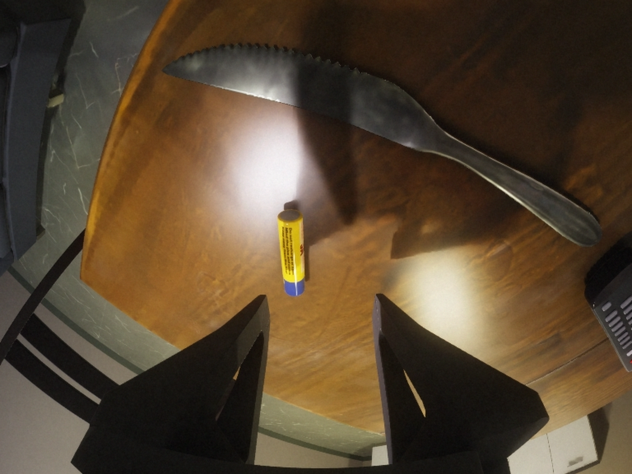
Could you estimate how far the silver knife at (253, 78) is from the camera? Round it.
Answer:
0.09 m
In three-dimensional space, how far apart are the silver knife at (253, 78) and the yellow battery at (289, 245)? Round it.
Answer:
0.07 m
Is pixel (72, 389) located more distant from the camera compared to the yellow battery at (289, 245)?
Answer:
yes
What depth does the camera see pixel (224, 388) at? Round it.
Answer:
0.06 m
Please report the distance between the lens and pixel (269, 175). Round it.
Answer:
0.11 m
